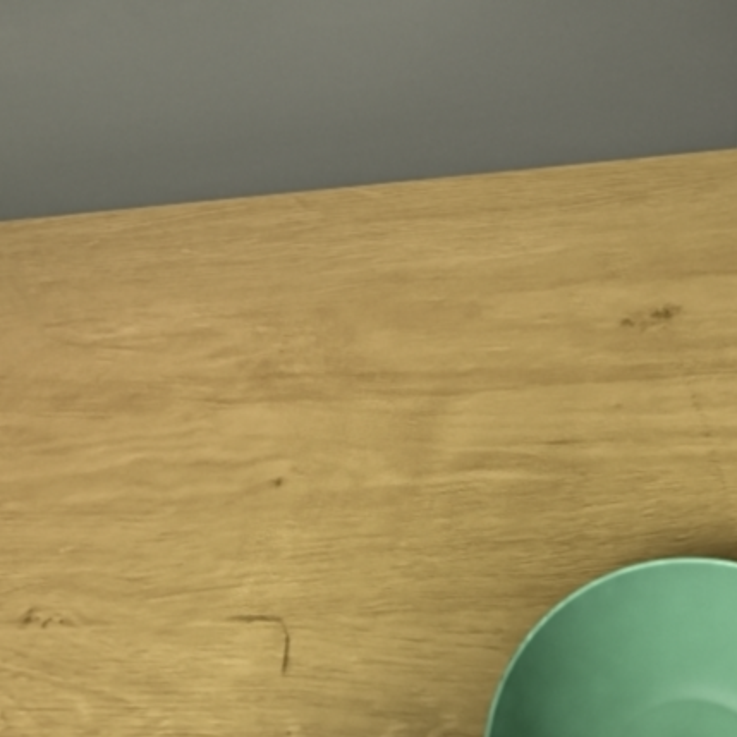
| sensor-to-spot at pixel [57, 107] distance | 104.7 cm |
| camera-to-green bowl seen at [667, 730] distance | 38.2 cm |
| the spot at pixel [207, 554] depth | 48.5 cm |
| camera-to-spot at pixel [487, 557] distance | 44.7 cm |
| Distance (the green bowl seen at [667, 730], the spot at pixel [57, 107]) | 88.3 cm |
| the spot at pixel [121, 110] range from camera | 104.5 cm |
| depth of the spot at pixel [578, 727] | 38.3 cm |
